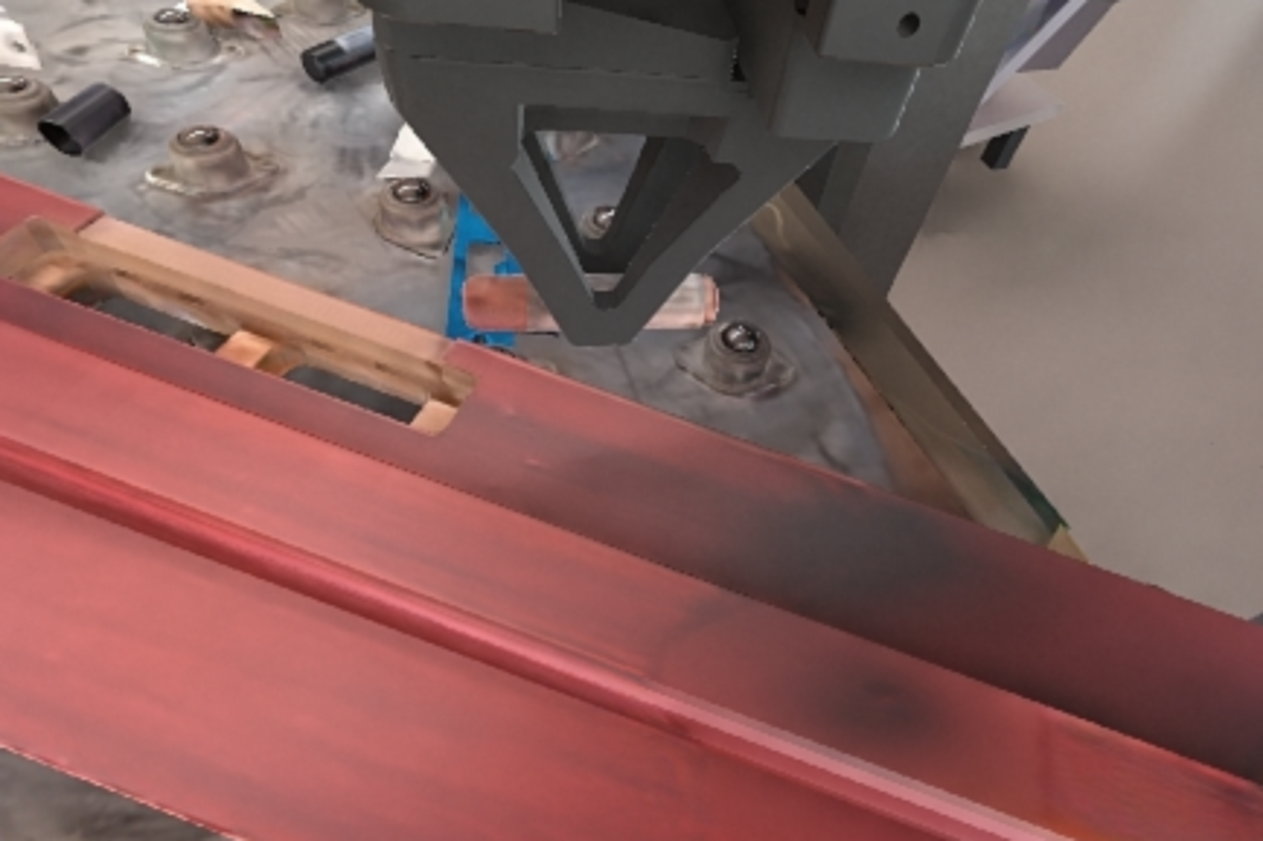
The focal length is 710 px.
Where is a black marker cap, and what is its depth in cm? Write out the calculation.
Position in the image: (59, 129)
Edge pixels: (50, 145), (119, 90)
Size in the image = sqrt((119 - 50)**2 + (145 - 90)**2) = 88 px
Actual size ~ 3.4 cm
Distance from the camera = focal length * actual size / size in the image = 710 * 3.4 / 88 = 27.4 cm
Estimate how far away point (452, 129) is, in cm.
9.7
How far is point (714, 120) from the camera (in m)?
0.106
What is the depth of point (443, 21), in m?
0.065
